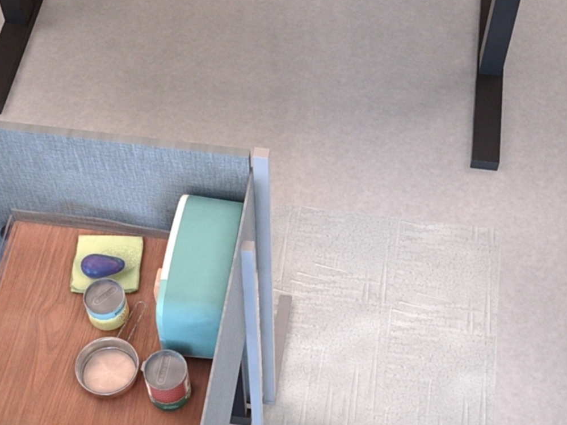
What's the as-the-crow-flies distance from the tomato sauce can at x=162, y=370 to the spot at pixel x=110, y=71? Measure in feet. Leave out the unit.
5
What's the distance to the tomato sauce can at x=162, y=370 from the camera position? Measure in feet. Leave out the unit.
5
Report the depth value at the saucepan at x=101, y=358. Measure in feet. Leave out the unit.
6
Which one's nearer, the spot at pixel x=15, y=90 or the purple egg-shaped toy at x=100, y=261?
purple egg-shaped toy at x=100, y=261
i need the depth for the spot at pixel x=246, y=130
Measure in feet. Leave out the unit.
9
